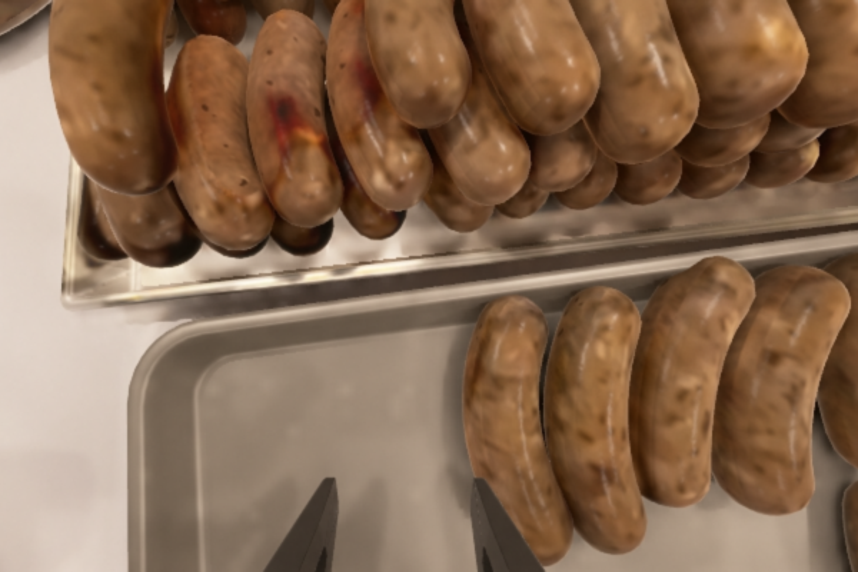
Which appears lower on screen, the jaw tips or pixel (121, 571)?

pixel (121, 571)

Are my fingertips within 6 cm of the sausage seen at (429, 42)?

no

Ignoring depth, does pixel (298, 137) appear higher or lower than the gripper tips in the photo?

higher

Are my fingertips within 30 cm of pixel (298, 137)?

yes

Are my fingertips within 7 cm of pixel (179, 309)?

no

